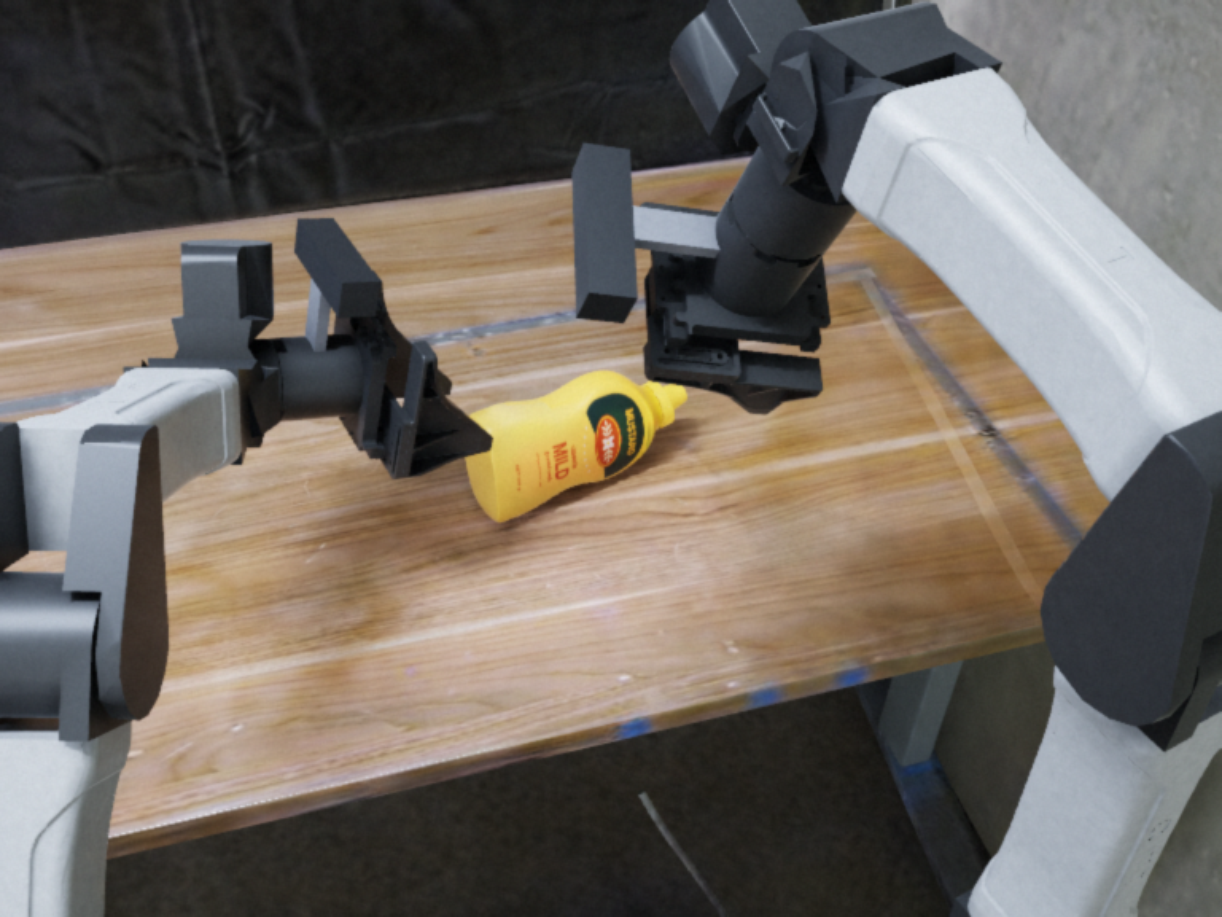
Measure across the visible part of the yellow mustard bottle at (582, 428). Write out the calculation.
True size: about 17.0 cm
Edge pixels: (467, 475), (657, 399)
Apparent size = sqrt((657 - 467)^2 + (475 - 399)^2) = 205 px
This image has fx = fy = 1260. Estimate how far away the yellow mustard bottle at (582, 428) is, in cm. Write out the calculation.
Distance from the camera = focal length * true size / apparent size = 1260 * 17.0 / 205 = 104.5 cm
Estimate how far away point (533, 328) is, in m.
1.235
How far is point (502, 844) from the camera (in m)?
1.789
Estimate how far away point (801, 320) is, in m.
0.683
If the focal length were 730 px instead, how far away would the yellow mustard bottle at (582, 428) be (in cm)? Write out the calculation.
Distance from the camera = focal length * true size / apparent size = 730 * 17.0 / 205 = 60.5 cm
